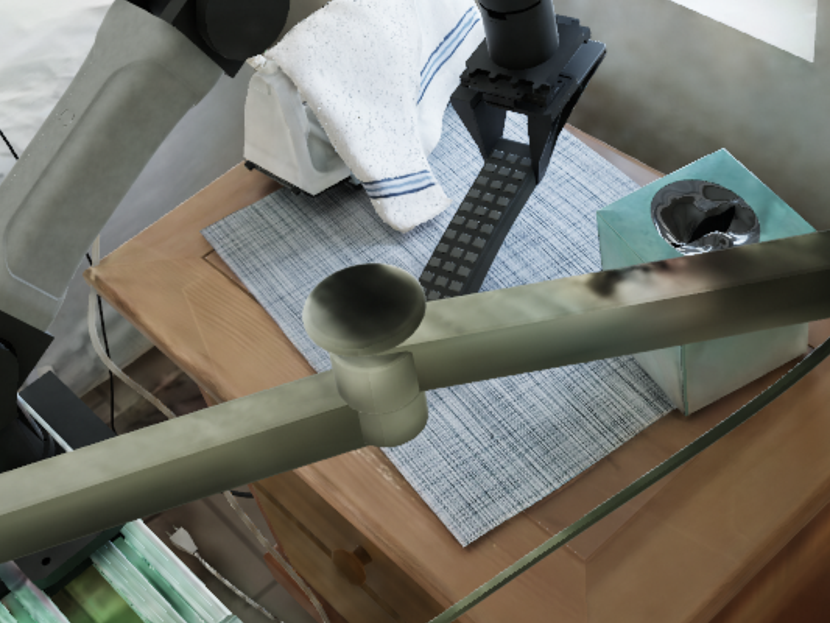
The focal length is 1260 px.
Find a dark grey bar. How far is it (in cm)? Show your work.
Position in the image: (488, 195)
Opposite edges: (456, 211), (505, 238)
Span in the image = √((505 − 456)² + (238 − 211)²) = 56 px
Real span ≈ 4.7 cm
Distance from the camera = focal length × real span ÷ span in the image = 1260 × 4.7 ÷ 56 = 105.8 cm
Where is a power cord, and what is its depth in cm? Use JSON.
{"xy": [181, 533], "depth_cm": 170.9}
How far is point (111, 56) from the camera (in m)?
0.745
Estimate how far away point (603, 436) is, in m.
0.948
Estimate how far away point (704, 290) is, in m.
0.409
